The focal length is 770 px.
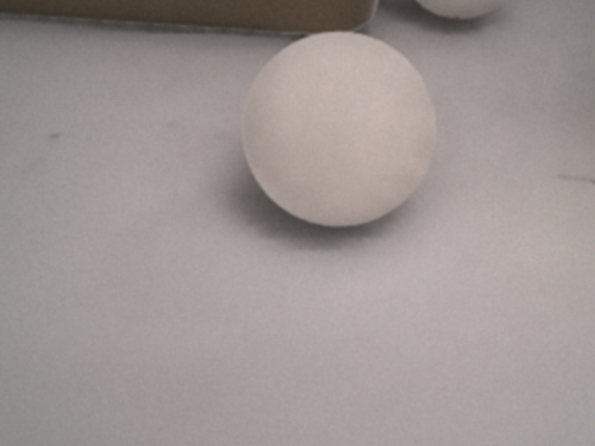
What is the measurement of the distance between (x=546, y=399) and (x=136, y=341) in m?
0.074

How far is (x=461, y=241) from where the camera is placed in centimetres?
16.3

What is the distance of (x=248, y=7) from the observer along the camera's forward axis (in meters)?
0.234

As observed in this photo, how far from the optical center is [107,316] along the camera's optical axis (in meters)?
0.152

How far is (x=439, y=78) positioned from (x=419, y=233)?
69mm

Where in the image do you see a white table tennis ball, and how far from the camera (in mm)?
[339, 160], 143 mm

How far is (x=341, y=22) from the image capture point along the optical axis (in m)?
0.232

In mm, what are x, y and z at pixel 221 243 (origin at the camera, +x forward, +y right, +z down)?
(167, -16, 4)

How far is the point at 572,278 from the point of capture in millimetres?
153

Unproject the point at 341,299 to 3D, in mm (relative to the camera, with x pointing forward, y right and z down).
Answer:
(152, 9, 15)

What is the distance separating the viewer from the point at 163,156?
0.193m

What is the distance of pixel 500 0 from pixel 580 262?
0.109m

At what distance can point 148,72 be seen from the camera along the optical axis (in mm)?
228

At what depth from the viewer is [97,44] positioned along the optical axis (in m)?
0.243

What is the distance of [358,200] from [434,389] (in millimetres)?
38
